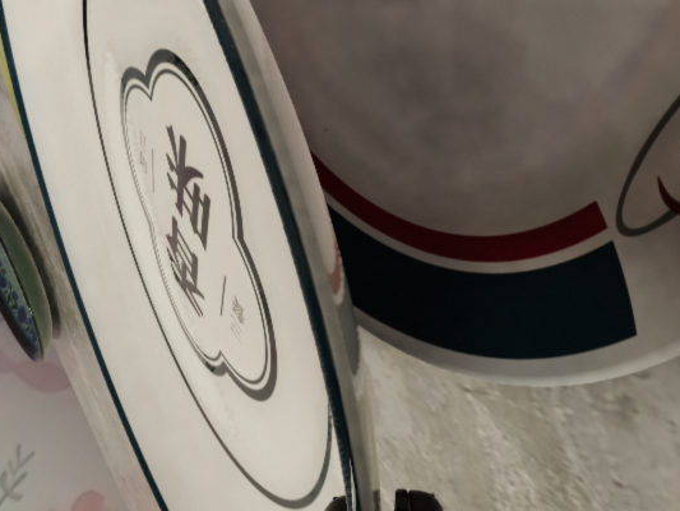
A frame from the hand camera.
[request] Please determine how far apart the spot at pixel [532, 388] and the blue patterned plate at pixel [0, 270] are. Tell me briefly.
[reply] approx 0.562 m
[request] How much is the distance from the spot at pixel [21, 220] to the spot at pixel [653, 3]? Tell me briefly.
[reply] 0.501 m or so.
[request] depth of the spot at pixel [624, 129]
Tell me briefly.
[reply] The spot at pixel [624, 129] sits about 0.113 m away.
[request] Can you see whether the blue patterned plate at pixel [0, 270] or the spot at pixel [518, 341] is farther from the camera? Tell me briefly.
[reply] It would be the blue patterned plate at pixel [0, 270].
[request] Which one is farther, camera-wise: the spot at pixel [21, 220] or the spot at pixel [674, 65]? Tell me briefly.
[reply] The spot at pixel [21, 220] sits farther back.
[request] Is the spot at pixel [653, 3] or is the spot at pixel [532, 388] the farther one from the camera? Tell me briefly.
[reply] the spot at pixel [532, 388]
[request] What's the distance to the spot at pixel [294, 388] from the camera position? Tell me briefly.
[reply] 0.129 m or so.
